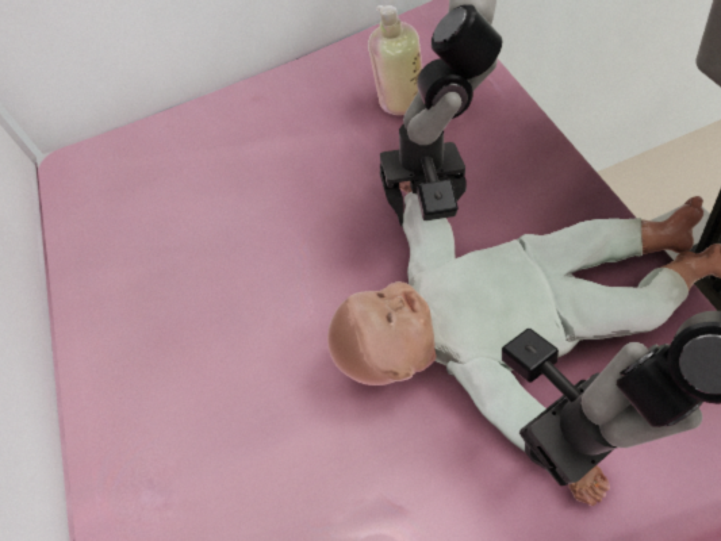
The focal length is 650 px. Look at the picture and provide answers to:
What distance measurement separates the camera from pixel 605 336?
768mm

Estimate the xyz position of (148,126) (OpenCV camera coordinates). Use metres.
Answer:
(-0.393, -0.266, 1.201)

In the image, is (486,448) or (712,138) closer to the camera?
(486,448)

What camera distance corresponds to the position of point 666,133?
1.865 meters

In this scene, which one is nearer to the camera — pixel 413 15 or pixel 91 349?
pixel 91 349

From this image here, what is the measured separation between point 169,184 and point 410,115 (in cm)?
49.0

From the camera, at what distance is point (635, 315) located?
0.755m

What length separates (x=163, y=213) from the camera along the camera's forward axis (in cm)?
106.5

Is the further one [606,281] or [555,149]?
[555,149]

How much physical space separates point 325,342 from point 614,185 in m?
1.288

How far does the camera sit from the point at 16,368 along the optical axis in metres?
0.849

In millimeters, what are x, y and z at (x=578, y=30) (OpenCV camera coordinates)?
(488, -538, 1451)

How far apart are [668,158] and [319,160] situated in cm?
125.1

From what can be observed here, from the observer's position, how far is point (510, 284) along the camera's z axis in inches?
31.50

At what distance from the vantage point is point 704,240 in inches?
50.25

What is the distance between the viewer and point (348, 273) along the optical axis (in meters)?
0.929

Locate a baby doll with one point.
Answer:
[451, 327]

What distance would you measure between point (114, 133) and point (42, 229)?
226mm

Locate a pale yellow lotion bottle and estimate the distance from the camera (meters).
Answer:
(392, 61), 0.999 meters
